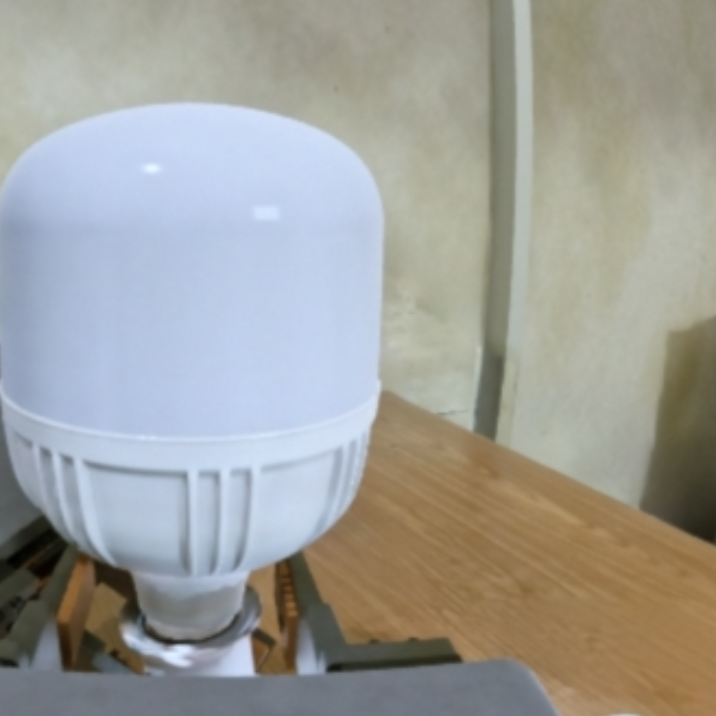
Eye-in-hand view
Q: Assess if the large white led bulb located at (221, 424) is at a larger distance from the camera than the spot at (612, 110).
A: no
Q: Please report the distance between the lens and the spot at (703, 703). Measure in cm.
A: around 37.1 cm
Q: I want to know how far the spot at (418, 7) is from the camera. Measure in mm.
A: around 990 mm
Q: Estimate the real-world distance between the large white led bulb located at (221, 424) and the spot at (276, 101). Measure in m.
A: around 0.857 m
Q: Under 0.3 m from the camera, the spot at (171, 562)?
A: yes
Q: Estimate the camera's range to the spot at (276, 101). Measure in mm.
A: around 908 mm
